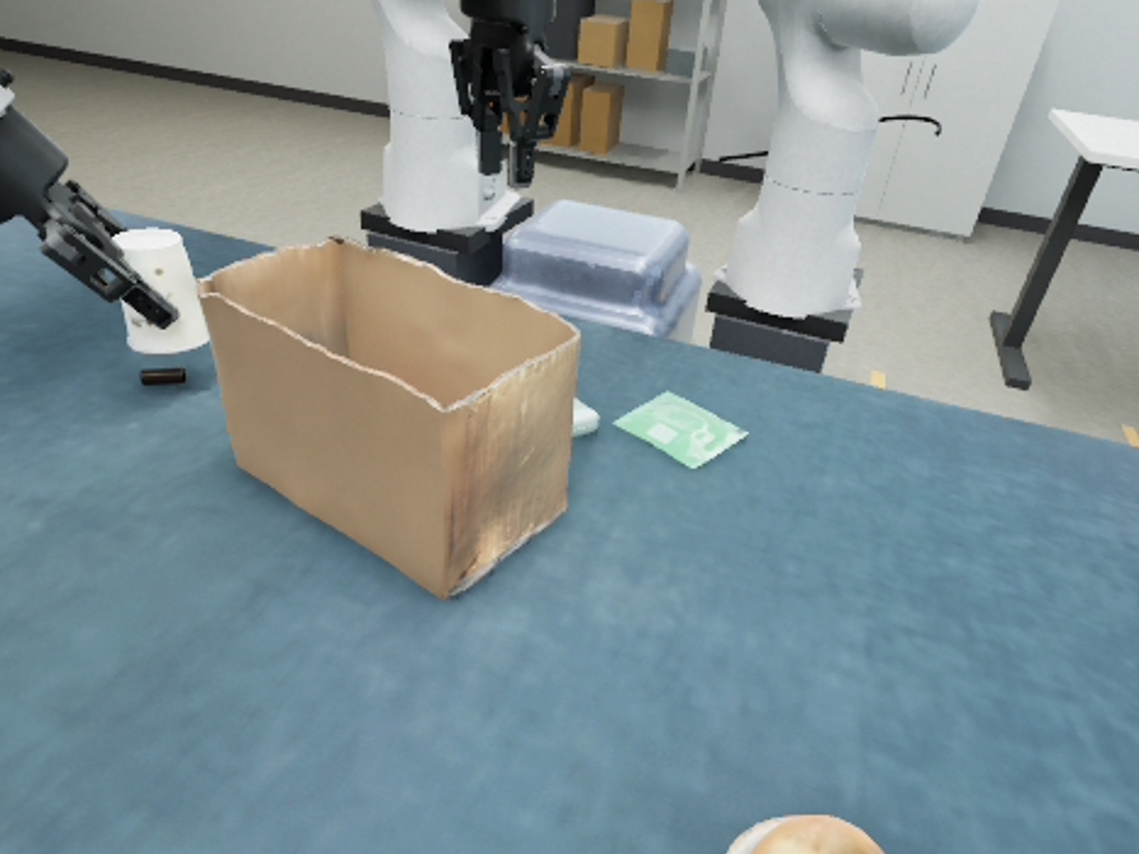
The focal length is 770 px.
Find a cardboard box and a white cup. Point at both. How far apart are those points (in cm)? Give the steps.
Cardboard box: pixel (418, 364), depth ≈ 61.7 cm
White cup: pixel (154, 250), depth ≈ 61.1 cm
Difference in the image plane ≈ 22.7 cm
Depth difference = 61.7 − 61.1 = 0.6 cm
Straight-line distance = √(difference in the image plane² + depth difference²) = √(22.7² + 0.6²) = 22.7 cm
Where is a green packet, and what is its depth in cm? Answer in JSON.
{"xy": [686, 423], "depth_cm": 71.2}
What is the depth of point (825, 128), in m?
0.805
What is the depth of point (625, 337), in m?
0.867
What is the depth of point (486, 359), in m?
0.575
